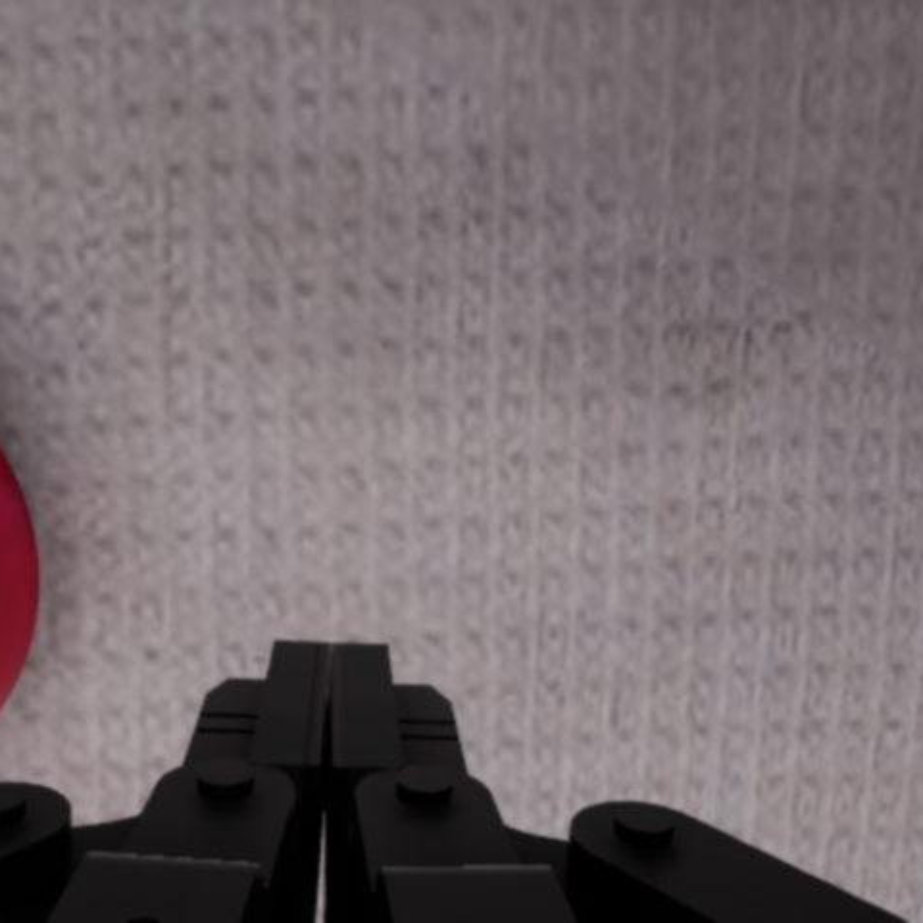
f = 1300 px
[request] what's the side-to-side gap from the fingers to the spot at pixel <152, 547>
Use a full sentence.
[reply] The arm's lateral step to align the jaws with the spot at pixel <152, 547> is 3.5 cm to the left.
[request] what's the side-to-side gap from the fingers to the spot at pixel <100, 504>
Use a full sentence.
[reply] The arm's lateral step to align the jaws with the spot at pixel <100, 504> is 4.5 cm to the left.
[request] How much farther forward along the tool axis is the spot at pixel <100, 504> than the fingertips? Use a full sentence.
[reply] For the fingertips to be even with the spot at pixel <100, 504>, the arm must advance 9.9 cm.
